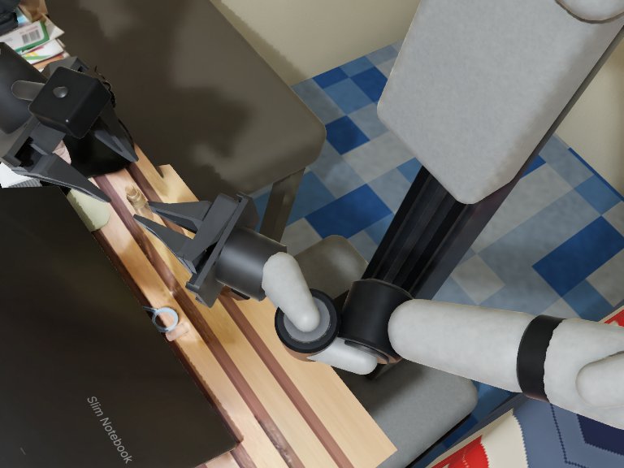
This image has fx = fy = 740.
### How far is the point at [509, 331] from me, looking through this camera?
The point at [509, 331] sits 55.2 centimetres from the camera.

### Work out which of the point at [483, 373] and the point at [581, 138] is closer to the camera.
In the comparison between the point at [483, 373] and the point at [581, 138], the closer to the camera is the point at [483, 373].

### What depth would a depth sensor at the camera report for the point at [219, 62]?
Looking through the camera, the point at [219, 62] is about 125.8 centimetres away.

